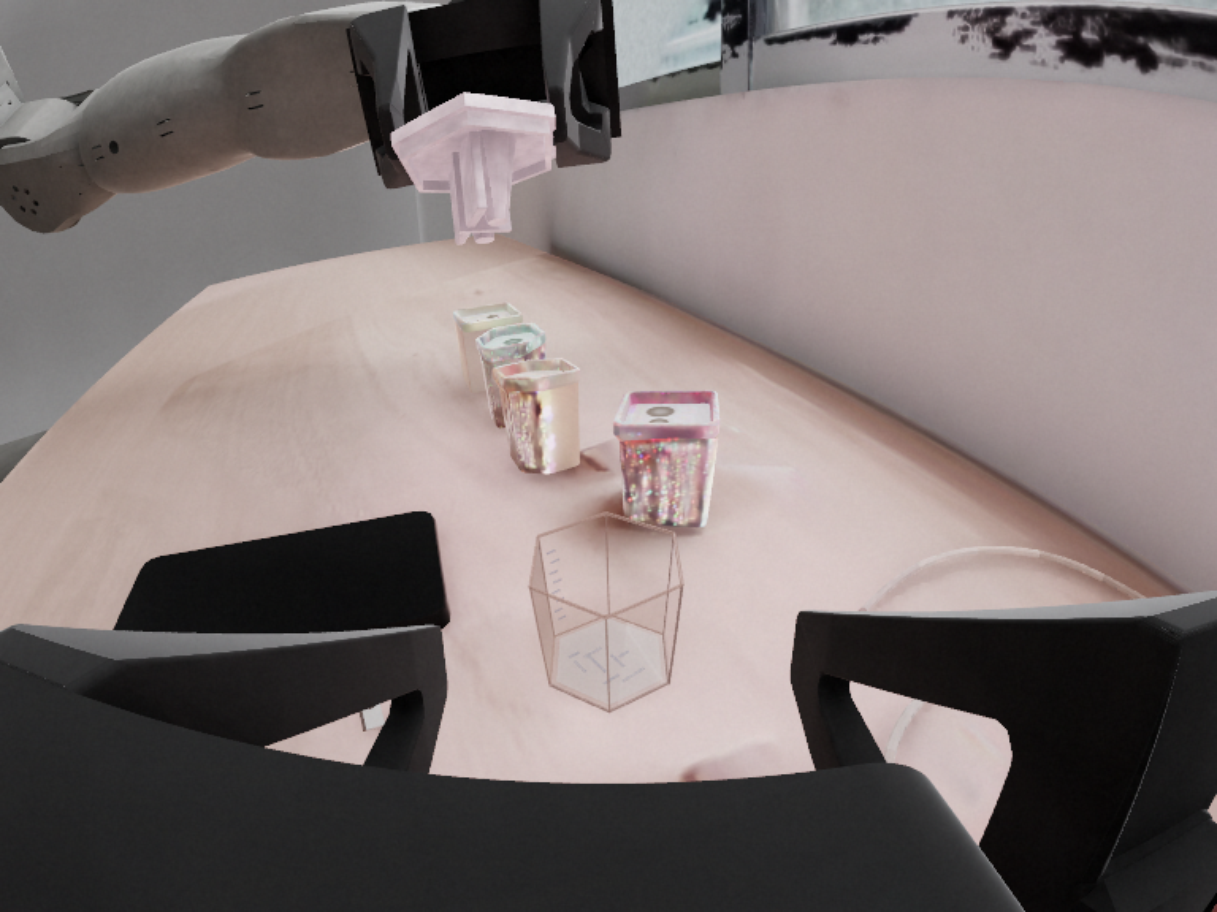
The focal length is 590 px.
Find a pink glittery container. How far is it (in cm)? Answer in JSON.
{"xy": [652, 480], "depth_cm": 23.8}
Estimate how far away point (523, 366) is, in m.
0.30
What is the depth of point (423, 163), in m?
0.13
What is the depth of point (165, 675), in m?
0.03
